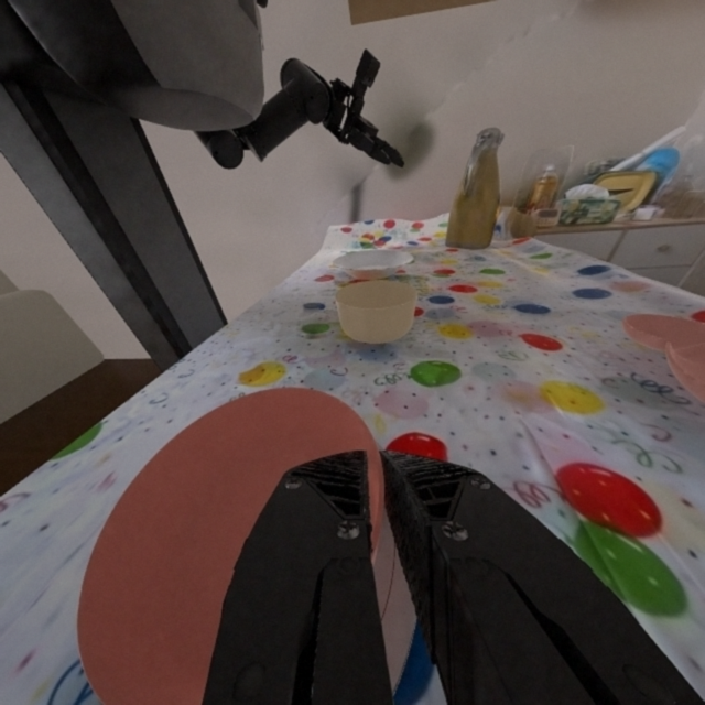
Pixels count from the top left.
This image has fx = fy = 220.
Operator: The gold bottle-shaped container seen at x=485, y=198 — how wide is it in reality? Give it in centimetres.
Robot: 12.0 centimeters
Operator: How much is the width of the cream bowl seen at x=383, y=322? Give it in centimetres.
Robot: 9.4 centimeters
Operator: What distance separates the gold bottle-shaped container seen at x=485, y=198 from the camera? Give it in centimetres.
Robot: 60.9 centimeters
